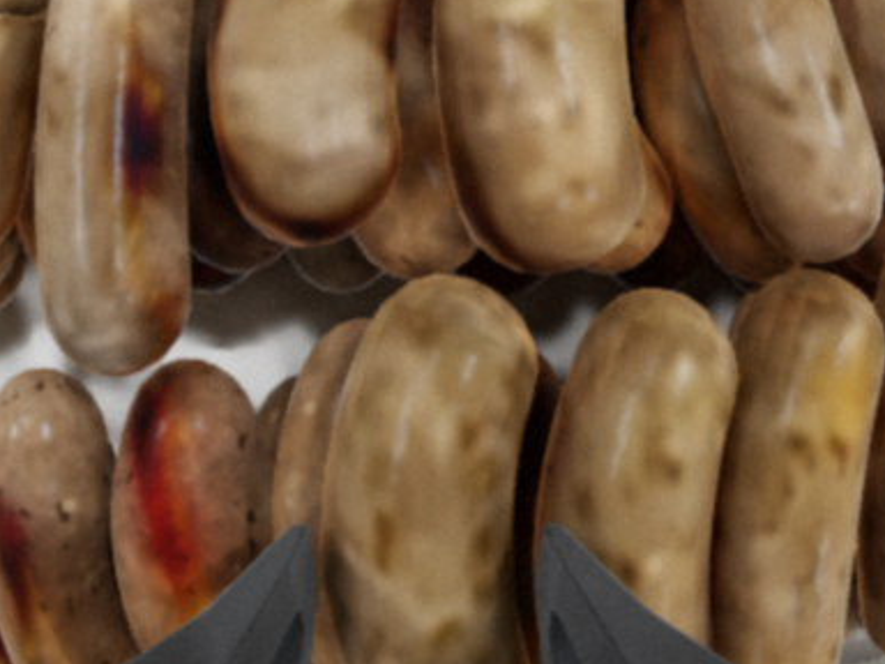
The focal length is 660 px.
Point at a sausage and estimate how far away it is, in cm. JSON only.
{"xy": [392, 637], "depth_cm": 10.1}
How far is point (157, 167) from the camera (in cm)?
10.5
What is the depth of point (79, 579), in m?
0.127
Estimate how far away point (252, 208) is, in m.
0.112
